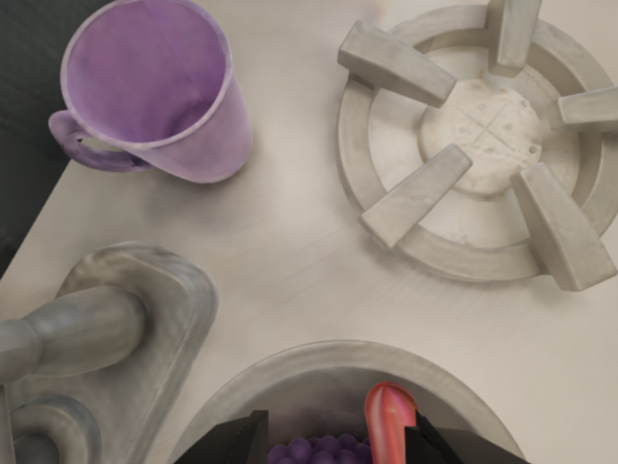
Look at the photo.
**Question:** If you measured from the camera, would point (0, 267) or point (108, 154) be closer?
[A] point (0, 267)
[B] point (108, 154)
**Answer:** B

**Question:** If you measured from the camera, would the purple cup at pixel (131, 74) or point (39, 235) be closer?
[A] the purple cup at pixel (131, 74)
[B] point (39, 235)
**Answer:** A

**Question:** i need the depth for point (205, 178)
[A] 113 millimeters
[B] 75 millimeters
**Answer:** A

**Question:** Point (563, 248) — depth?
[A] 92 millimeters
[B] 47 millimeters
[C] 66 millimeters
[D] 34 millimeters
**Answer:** A

